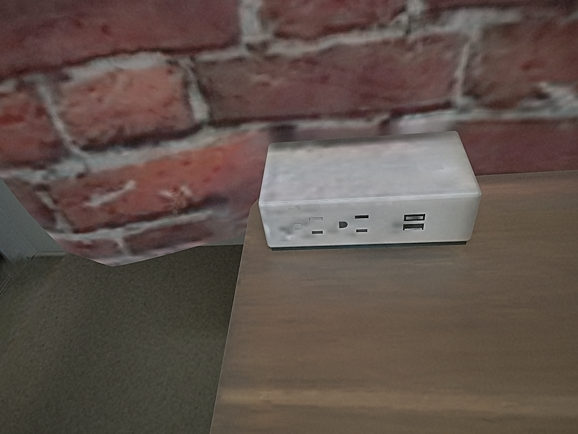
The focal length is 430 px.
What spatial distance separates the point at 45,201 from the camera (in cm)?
34.7

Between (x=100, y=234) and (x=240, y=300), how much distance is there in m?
0.17

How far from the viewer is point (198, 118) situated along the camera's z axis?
317mm

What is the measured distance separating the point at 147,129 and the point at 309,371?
205 mm

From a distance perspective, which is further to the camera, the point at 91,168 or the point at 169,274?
the point at 169,274

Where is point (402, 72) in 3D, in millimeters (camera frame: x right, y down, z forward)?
(77, -98, 291)

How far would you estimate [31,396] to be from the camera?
46.90 inches

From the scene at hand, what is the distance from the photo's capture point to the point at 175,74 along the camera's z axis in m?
0.29

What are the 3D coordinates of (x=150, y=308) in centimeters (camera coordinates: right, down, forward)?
(-44.2, 29.1, 135.5)

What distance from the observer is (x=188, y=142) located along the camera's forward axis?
327 mm

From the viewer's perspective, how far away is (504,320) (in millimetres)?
251

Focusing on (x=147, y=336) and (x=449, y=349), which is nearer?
(x=449, y=349)

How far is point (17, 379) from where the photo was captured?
4.050 feet

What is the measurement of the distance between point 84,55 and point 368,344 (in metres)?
0.25

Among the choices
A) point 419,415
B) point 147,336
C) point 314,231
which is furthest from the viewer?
point 147,336

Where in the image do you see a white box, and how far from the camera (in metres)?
(322, 197), 0.274 metres

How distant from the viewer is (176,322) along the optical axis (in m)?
1.30

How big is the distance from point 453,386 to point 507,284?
0.08 metres
